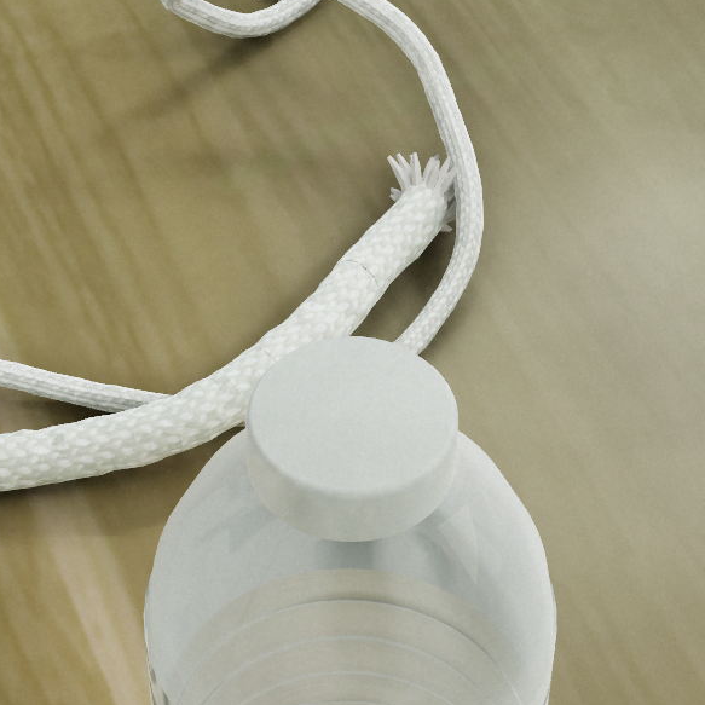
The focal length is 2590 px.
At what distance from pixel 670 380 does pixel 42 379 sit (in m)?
0.14

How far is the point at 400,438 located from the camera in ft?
1.15

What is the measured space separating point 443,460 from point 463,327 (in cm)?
26.7

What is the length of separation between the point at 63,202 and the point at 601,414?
145 mm

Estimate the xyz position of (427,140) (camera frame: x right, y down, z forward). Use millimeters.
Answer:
(19, -53, 657)

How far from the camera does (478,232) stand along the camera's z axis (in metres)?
0.62

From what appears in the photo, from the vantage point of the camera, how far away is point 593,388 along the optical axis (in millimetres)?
603

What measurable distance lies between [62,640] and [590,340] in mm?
147

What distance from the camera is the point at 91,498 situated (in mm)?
580

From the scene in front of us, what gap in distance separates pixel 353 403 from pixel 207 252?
0.922 ft

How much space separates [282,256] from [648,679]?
14.6 cm

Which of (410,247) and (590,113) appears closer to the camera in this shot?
(410,247)

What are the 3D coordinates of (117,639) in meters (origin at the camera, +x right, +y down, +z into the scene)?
(-0.050, 0.062, 0.555)

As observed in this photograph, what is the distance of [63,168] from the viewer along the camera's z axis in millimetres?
649

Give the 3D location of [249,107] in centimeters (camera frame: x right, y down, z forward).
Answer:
(-2.6, -6.3, 66.5)

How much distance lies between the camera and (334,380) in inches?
14.03

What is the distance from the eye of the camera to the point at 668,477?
23.05 inches

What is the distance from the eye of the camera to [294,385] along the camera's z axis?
1.167 ft

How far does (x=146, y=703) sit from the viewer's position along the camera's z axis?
1.785 ft
